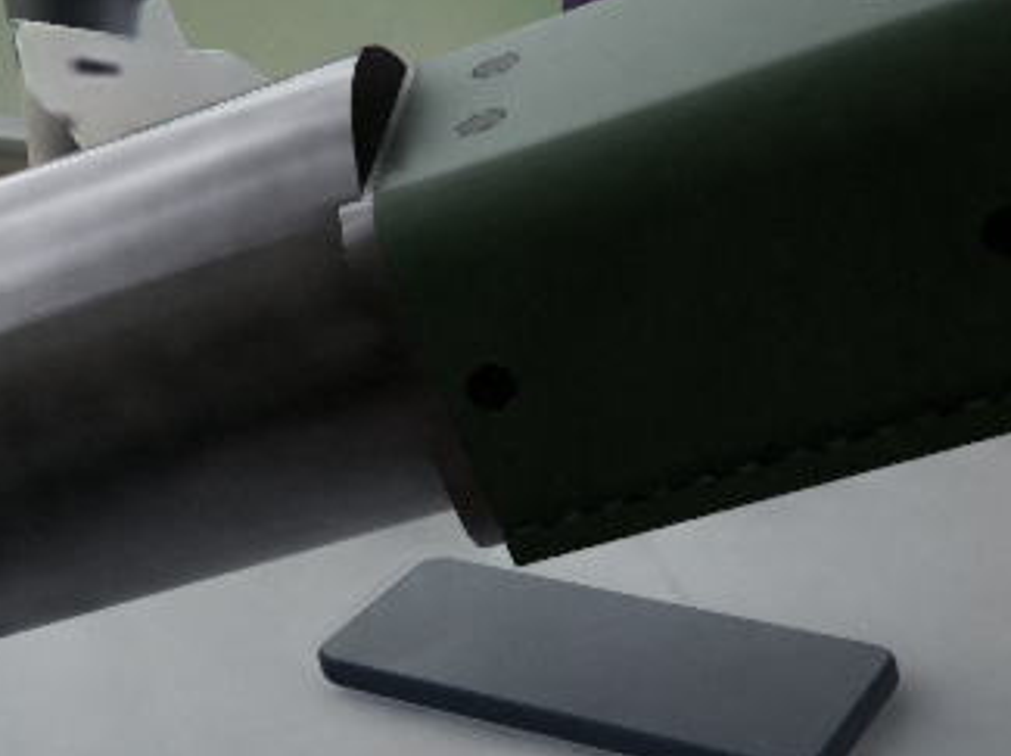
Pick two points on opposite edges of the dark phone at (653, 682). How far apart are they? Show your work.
Real size ≈ 17.2 cm
Edges: (352, 621), (867, 726)
Size in pixels = sqrt((867 - 352)^2 + (726 - 621)^2) = 526 px
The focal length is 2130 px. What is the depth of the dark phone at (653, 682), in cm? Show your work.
Depth = focal length * real size / size in pixels = 2130 * 17.2 / 526 = 69.7 cm
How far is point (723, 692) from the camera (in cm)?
64.7
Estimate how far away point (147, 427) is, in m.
0.286
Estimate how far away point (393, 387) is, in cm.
27.8
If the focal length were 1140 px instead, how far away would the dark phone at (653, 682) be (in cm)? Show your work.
Depth = focal length * real size / size in pixels = 1140 * 17.2 / 526 = 37.3 cm
